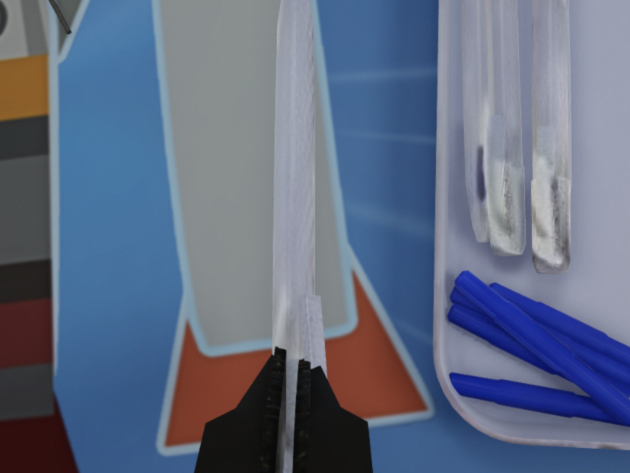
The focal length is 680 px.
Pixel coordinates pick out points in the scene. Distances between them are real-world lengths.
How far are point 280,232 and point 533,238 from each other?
0.246 feet

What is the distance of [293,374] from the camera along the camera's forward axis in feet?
0.497

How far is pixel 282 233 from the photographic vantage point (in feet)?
0.521

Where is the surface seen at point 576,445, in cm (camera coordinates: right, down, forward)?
(6.7, 5.4, 17.5)

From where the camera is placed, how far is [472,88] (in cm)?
20.2

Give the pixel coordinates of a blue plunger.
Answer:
[601,346]

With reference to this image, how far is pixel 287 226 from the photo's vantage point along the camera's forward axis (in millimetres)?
159

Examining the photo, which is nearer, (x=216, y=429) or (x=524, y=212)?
(x=216, y=429)

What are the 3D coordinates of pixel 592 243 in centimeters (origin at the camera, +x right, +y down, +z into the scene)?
(8.2, 0.2, 20.0)

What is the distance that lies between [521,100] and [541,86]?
1.6cm

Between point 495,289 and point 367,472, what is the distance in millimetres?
95

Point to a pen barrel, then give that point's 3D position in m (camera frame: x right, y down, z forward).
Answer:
(478,90), at (0.049, -0.043, 0.201)

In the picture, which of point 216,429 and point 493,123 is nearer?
point 216,429

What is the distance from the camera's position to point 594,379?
183mm

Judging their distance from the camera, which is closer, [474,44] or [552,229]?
[552,229]

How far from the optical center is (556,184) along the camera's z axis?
7.36 inches

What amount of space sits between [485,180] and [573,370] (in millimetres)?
58

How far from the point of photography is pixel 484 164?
197mm

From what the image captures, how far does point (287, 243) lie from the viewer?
15.8 centimetres
